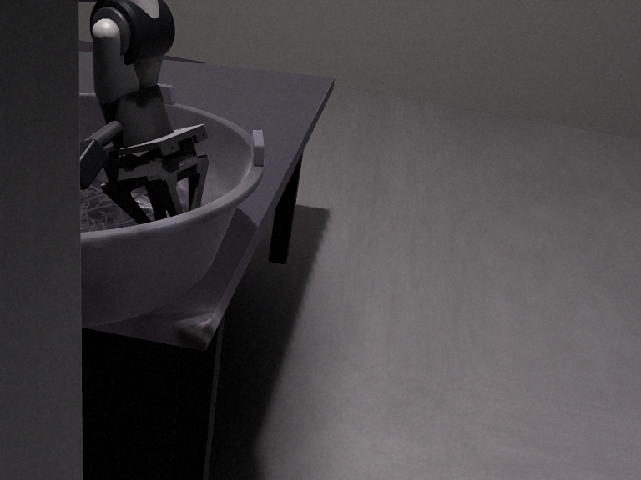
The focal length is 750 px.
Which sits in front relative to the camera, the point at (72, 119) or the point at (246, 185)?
It looks like the point at (72, 119) is nearer.

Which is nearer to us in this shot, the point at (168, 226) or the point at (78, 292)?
The point at (78, 292), I think.

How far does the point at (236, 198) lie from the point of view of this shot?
Somewhere near 67.8cm.

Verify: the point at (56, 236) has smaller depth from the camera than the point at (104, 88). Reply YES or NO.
YES

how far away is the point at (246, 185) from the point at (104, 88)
Approximately 15.2cm.

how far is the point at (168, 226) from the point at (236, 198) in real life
roughly 8.2cm

